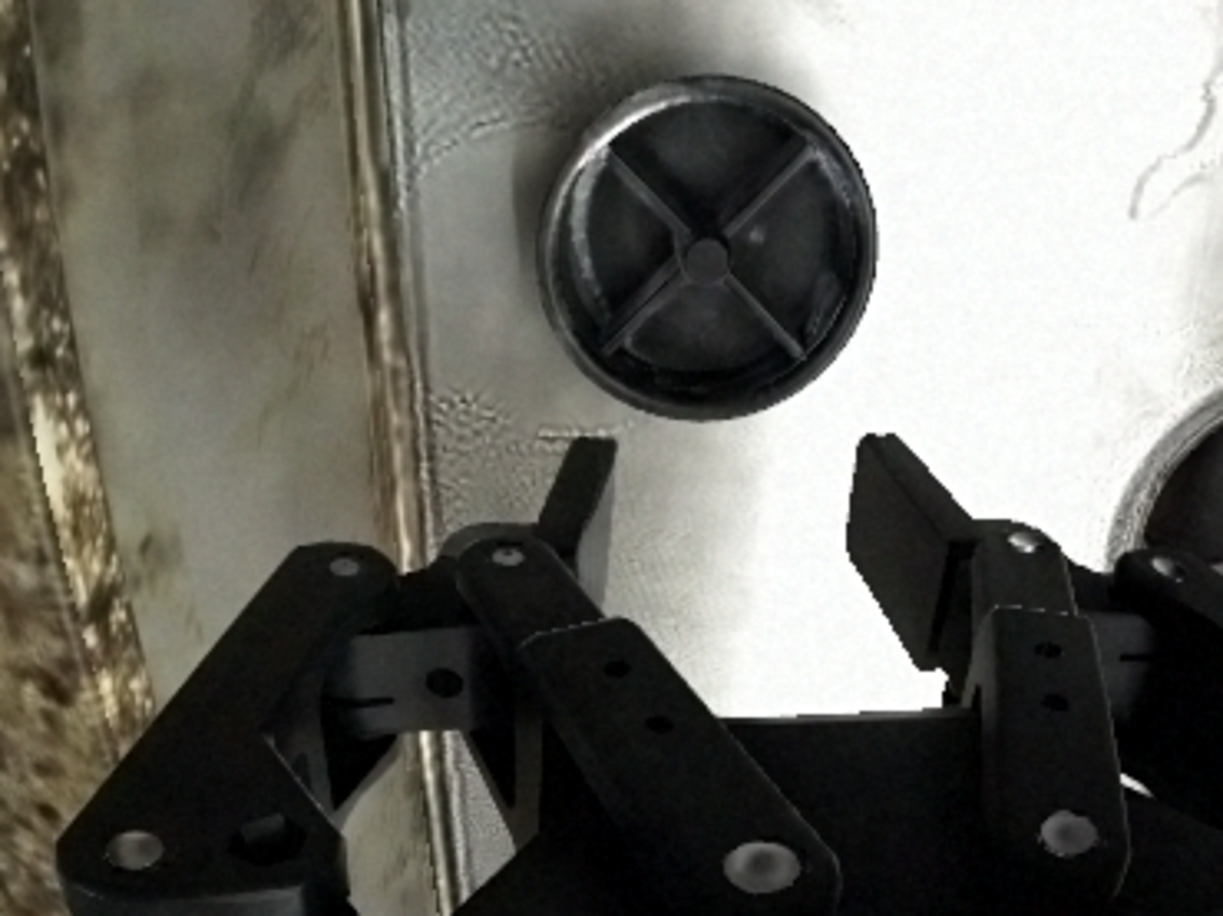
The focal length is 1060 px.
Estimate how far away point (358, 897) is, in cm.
30.7
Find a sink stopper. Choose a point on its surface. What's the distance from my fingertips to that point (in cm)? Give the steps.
Where the fingertips would meet: at (731, 482), depth ~ 16.9 cm
Sink stopper: at (709, 279), depth ~ 24.4 cm
Forward = object depth - fingertip depth = 24.4 - 16.9 = 7.5 cm
Right of the fingertips ~ 1.2 cm
Down from the fingertips ~ -3.9 cm
Straight-line distance = sqrt(forward**2 + right**2 + down**2) = sqrt(7.5**2 + 1.2**2 + (-3.9)**2) = 8.5 cm
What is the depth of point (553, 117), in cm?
26.5
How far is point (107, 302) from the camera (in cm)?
17.2
